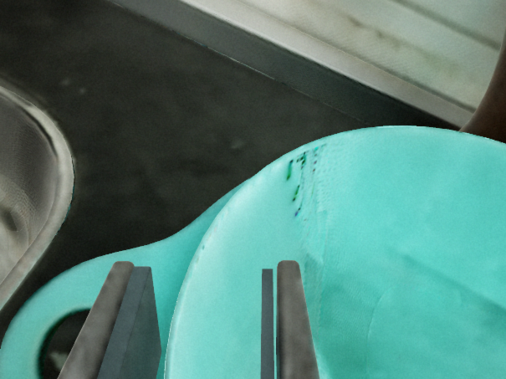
Pixel x=431, y=193 is positioned to the gripper's right.
The left/right gap between the gripper fingers and pixel x=400, y=140 measures 6 cm to the right.
Pixel x=217, y=247 lies roughly 7 cm from the fingertips.
Projected onto the approach axis, the distance from the fingertips to pixel x=400, y=140 comes to 13 cm.
